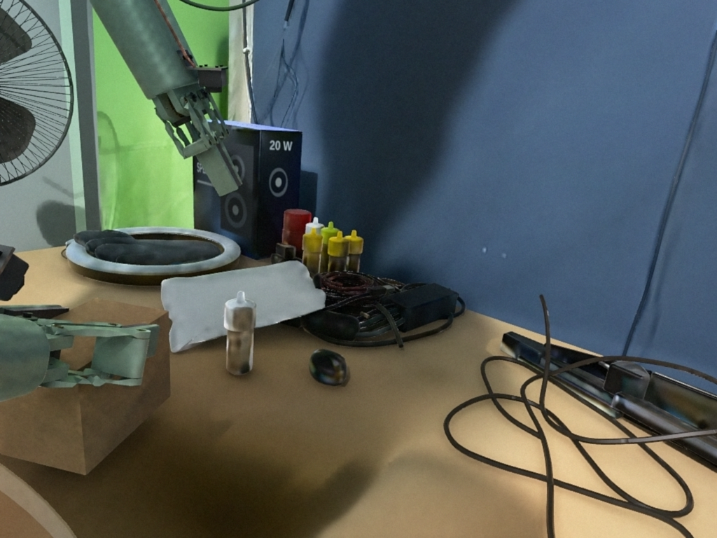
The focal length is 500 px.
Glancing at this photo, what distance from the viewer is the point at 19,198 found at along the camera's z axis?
1.561 metres

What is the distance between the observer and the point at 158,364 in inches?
15.34

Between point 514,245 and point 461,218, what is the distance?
3.76 inches

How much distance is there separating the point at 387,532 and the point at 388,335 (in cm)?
30.3

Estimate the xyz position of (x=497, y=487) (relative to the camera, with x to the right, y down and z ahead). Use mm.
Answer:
(105, 165, 375)

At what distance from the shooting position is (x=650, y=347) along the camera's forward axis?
644 millimetres

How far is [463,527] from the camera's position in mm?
335

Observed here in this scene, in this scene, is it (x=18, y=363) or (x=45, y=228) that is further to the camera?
(x=45, y=228)

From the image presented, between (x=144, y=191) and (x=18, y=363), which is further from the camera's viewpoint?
(x=144, y=191)

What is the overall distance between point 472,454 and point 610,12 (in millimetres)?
549

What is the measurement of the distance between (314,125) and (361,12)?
21.2cm

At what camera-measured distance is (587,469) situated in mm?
406

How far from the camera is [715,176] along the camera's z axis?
570 millimetres

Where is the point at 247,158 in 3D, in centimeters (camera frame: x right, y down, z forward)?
(-18.1, -18.0, 81.0)

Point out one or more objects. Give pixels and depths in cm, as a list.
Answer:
- yellow capped bottle (342, 251): 73.0 cm
- standing fan (21, 120): 101.6 cm
- long black cable (677, 514): 36.1 cm
- white capped bottle (244, 321): 46.9 cm

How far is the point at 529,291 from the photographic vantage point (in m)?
0.733

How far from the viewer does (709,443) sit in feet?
1.355

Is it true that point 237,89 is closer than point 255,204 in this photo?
No
